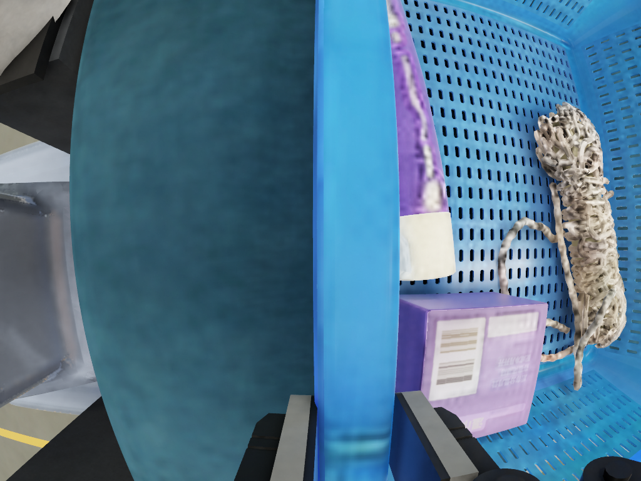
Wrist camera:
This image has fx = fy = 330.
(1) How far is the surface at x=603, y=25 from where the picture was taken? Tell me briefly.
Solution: Approximately 6.0 inches.
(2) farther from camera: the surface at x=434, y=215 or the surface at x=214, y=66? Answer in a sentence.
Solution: It would be the surface at x=214, y=66.
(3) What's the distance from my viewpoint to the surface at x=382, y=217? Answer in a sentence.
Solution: It's 2.5 inches away.
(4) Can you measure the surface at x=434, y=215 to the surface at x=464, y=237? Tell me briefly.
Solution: approx 1.9 inches
